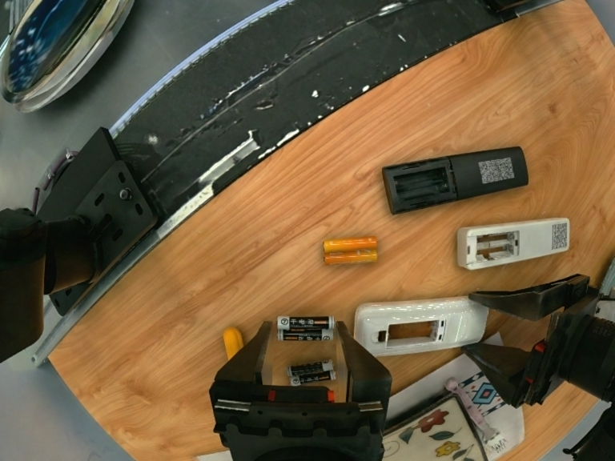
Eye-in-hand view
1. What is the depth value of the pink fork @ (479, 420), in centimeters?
23.2
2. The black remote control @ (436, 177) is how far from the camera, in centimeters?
21.6
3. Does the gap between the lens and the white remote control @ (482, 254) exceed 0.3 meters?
no
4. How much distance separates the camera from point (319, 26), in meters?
0.201
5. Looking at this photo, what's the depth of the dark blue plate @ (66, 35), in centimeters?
15.4
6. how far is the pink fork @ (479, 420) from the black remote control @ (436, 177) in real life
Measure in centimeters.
29.6
